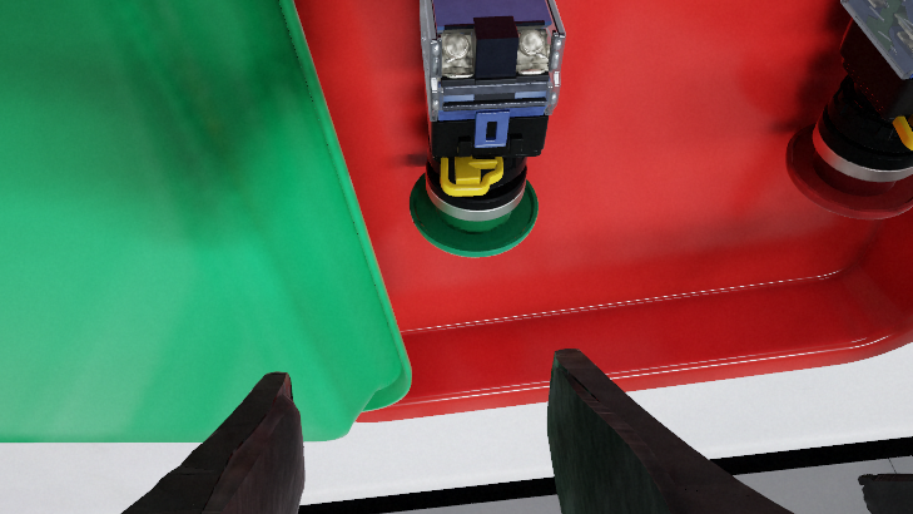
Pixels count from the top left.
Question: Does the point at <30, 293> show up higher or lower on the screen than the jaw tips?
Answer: Higher

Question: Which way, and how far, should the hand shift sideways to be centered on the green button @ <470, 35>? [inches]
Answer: 0.3 inches right

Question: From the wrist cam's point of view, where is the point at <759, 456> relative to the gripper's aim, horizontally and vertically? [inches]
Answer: 8.8 inches right and 9.5 inches down

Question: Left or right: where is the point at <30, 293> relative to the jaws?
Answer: Left

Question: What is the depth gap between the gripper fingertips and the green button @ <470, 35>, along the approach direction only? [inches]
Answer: 2.0 inches

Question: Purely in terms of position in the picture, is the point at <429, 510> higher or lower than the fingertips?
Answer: Lower

